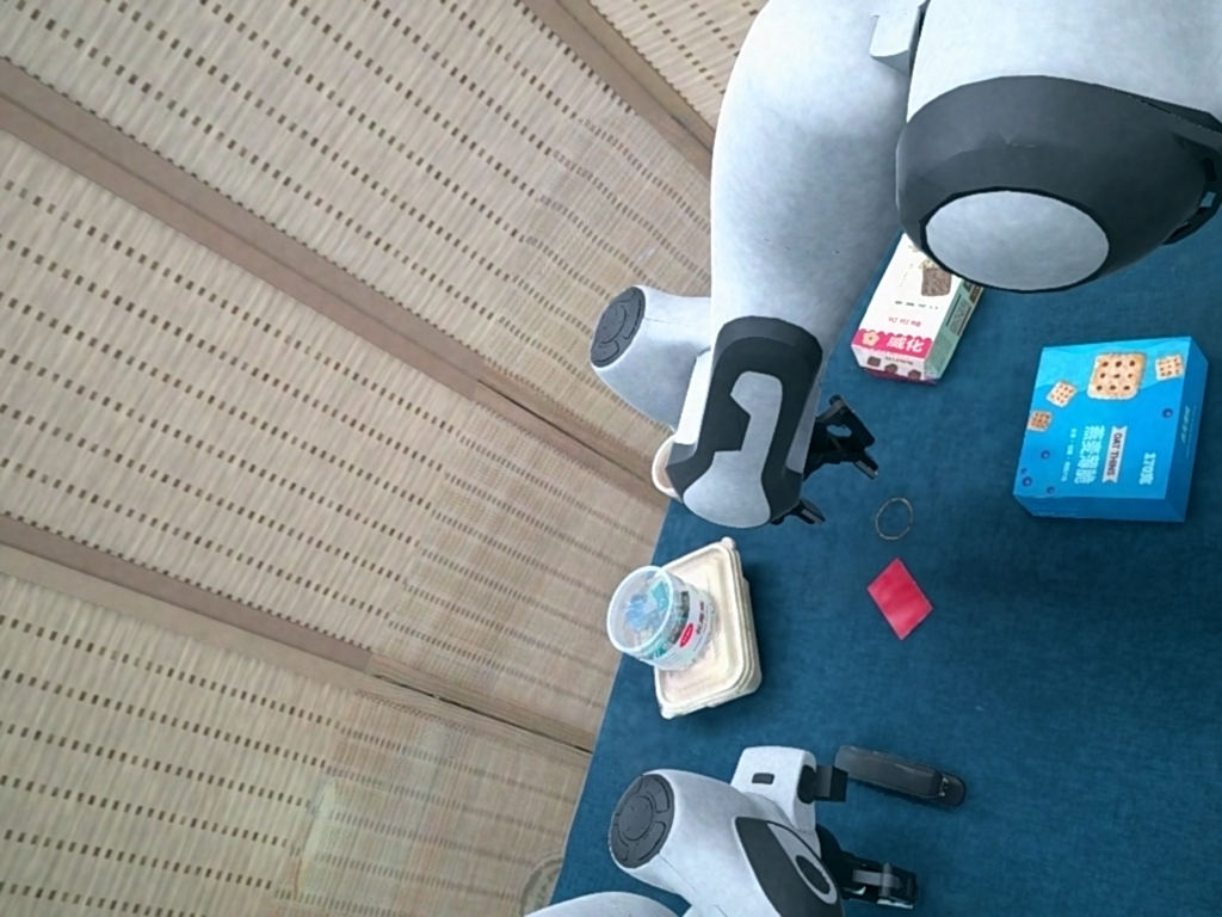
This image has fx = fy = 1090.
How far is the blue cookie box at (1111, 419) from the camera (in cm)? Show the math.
True size ~ 16.8 cm
Edges: (1098, 518), (1123, 341)
Size in pixels = sqrt((1123 - 1098)**2 + (518 - 341)**2) = 179 px
Depth = focal length * true size / size in pixels = 1090 * 16.8 / 179 = 102.3 cm
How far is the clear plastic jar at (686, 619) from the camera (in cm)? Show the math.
True size ~ 9.7 cm
Edges: (662, 669), (701, 589)
Size in pixels = sqrt((701 - 662)**2 + (669 - 589)**2) = 89 px
Depth = focal length * true size / size in pixels = 1090 * 9.7 / 89 = 118.8 cm
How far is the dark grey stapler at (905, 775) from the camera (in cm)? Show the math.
True size ~ 12.5 cm
Edges: (836, 756), (966, 793)
Size in pixels = sqrt((966 - 836)**2 + (793 - 756)**2) = 135 px
Depth = focal length * true size / size in pixels = 1090 * 12.5 / 135 = 100.9 cm
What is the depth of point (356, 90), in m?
1.413
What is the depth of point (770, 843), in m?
0.764
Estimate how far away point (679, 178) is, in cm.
169.8
